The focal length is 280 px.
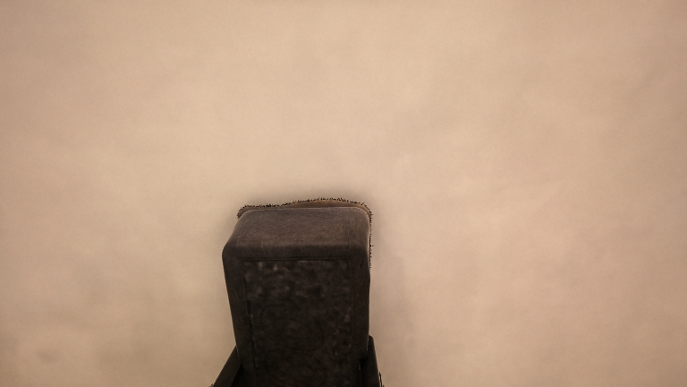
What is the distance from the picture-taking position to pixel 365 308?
94 millimetres

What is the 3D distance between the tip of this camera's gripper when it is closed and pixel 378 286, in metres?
0.042

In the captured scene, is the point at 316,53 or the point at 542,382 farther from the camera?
the point at 542,382

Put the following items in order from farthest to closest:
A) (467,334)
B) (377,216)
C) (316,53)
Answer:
(467,334), (377,216), (316,53)

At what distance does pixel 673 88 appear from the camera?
110 mm

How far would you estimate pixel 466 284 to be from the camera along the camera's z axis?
134 millimetres

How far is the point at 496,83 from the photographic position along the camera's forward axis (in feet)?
0.341

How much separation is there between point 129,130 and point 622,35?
182 millimetres

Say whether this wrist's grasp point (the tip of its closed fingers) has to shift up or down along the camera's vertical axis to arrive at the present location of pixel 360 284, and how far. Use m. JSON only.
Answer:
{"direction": "up", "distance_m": 0.040}

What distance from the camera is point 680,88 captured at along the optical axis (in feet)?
0.363

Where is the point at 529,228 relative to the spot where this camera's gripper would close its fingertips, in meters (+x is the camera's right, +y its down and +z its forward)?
(0.099, -0.053, 0.005)

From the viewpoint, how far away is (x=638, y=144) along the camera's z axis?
11.7cm

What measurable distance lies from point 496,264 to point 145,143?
6.15 inches

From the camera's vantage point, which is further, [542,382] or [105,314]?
[542,382]

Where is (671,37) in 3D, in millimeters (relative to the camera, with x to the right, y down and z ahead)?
(122, -58, 104)

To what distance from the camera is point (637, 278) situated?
0.142 meters

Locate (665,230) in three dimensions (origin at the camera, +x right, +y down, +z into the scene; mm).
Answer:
(155, 18, 133)

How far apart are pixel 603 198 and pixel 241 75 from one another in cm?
16.0

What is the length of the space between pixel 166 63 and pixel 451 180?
113 mm

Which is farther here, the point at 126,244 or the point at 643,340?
the point at 643,340

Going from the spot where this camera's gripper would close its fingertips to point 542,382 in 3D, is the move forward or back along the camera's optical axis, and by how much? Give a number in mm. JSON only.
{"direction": "forward", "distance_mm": 42}

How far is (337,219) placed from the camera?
0.099 meters

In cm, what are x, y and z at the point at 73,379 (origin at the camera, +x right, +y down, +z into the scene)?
(-13.0, 8.9, 13.4)

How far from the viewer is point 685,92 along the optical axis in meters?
0.111

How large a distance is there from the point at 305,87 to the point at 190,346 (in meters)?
0.130

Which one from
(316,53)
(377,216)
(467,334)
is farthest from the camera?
(467,334)

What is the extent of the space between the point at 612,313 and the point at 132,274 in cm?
23.7
